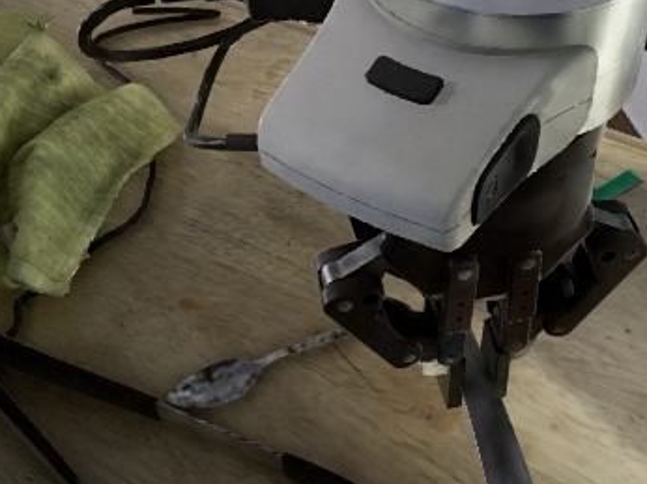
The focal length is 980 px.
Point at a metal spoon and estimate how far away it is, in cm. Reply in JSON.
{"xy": [223, 384], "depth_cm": 54.6}
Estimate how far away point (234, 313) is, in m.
0.583
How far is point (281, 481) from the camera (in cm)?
50.7
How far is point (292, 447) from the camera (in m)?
0.521
